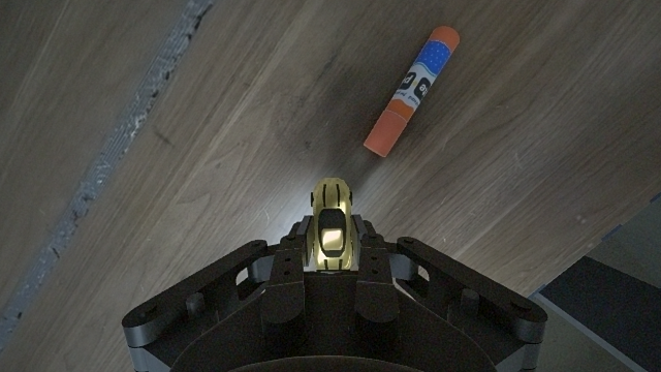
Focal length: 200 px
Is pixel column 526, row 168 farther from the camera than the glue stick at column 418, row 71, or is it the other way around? pixel column 526, row 168
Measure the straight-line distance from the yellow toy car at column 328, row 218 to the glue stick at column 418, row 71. 14.5 cm
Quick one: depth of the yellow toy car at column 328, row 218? 14.4 cm
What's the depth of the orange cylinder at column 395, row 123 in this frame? 17.6 cm
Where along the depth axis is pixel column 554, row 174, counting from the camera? 20.9 cm
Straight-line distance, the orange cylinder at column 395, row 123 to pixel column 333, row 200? 9.1 cm
